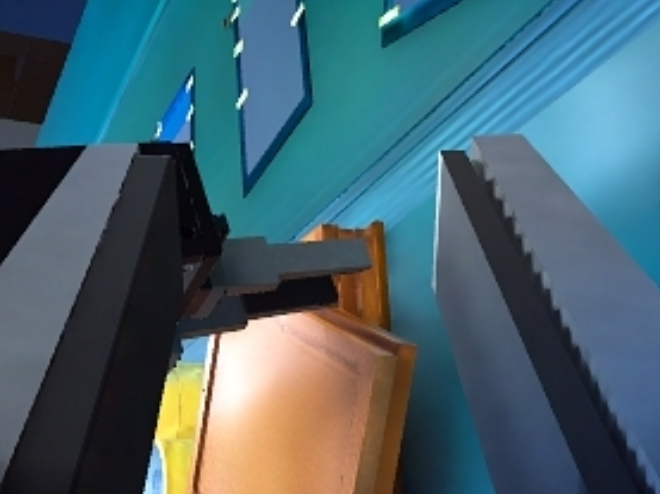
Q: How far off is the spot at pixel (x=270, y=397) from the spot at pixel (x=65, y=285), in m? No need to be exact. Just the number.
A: 0.52
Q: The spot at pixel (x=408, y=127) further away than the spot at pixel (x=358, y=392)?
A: yes
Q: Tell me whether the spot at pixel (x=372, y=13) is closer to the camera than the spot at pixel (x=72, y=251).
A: no
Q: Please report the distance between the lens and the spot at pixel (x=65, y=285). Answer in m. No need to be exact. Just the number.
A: 0.06
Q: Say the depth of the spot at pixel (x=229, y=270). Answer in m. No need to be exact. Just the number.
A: 0.38
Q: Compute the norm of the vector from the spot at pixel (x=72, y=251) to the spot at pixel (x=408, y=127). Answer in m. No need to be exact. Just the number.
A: 0.54
